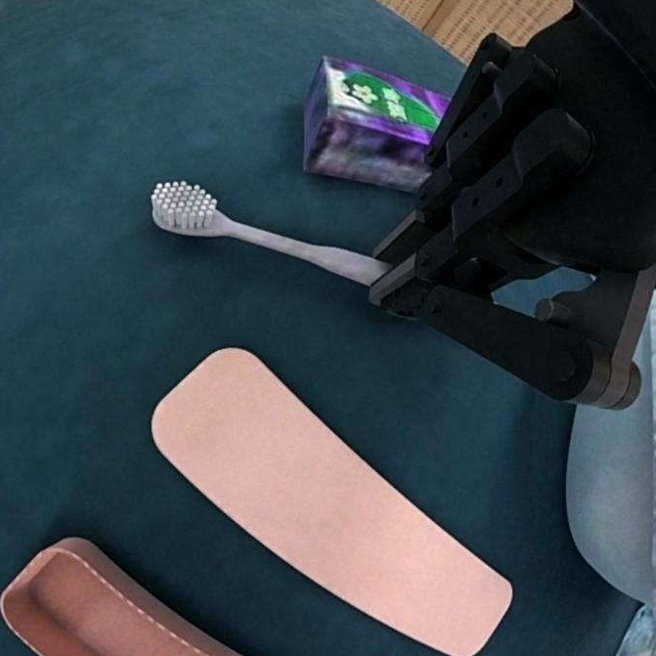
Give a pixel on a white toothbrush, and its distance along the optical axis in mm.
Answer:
[170,202], 117 mm

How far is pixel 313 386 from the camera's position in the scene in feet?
0.463

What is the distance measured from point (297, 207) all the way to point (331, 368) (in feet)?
0.252

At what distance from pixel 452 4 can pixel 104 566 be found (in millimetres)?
1147

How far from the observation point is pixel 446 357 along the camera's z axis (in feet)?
0.557

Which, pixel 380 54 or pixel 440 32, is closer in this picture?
pixel 380 54

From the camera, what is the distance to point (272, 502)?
118 mm

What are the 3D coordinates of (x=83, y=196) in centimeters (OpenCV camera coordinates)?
(-10.8, -5.6, 12.5)

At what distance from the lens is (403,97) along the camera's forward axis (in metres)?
0.161

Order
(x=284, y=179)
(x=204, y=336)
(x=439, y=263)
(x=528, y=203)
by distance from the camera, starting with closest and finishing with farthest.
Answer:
(x=528, y=203) → (x=439, y=263) → (x=204, y=336) → (x=284, y=179)

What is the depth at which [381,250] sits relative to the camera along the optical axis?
14.5 centimetres

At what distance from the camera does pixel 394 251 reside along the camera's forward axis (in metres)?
0.141

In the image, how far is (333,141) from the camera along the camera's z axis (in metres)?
0.151

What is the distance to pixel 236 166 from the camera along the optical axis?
0.518ft

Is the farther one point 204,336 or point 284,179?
point 284,179

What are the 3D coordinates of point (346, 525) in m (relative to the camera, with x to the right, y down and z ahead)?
(0.007, 0.076, 0.125)

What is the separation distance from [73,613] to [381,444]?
0.471 ft

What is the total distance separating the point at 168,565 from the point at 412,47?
1.398ft
